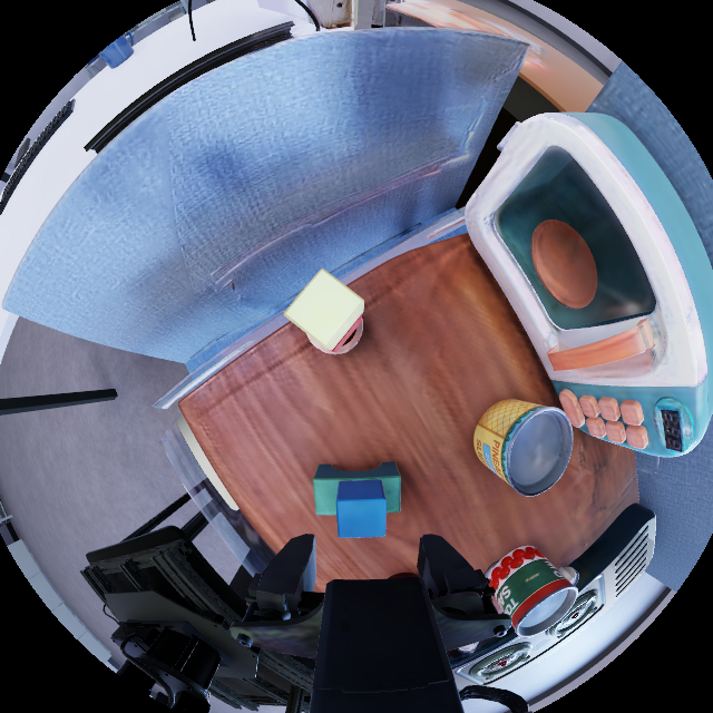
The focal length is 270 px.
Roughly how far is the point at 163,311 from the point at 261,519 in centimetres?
29.5

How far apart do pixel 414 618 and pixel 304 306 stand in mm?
132

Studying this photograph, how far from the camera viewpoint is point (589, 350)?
12.6 centimetres

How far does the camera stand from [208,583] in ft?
0.76

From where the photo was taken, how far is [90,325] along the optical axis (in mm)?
229

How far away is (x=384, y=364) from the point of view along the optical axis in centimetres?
20.7

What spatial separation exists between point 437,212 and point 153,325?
0.52 m

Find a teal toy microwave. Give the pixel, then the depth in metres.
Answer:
(646, 357), 0.092 metres

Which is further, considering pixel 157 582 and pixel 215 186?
pixel 157 582

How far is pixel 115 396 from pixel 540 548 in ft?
4.75

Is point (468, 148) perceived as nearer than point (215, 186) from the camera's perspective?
No

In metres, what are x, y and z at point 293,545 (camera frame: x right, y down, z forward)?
(-0.030, 0.089, 0.106)

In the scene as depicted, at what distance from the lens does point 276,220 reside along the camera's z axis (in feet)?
0.94

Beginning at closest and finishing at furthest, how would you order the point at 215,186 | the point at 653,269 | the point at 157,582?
the point at 653,269, the point at 215,186, the point at 157,582

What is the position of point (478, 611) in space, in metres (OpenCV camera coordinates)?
(0.045, 0.094, 0.063)

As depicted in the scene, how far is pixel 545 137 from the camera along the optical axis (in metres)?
0.08

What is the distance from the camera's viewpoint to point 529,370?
20.6 centimetres

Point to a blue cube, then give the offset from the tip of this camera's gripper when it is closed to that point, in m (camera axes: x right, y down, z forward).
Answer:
(362, 517), offset (-0.002, -0.004, 0.025)

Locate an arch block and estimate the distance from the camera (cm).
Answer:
[324, 474], 18.3 cm

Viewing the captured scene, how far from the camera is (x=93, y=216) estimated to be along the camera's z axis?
14.1 cm

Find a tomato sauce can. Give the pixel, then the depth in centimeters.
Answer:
(540, 601), 12.3 centimeters
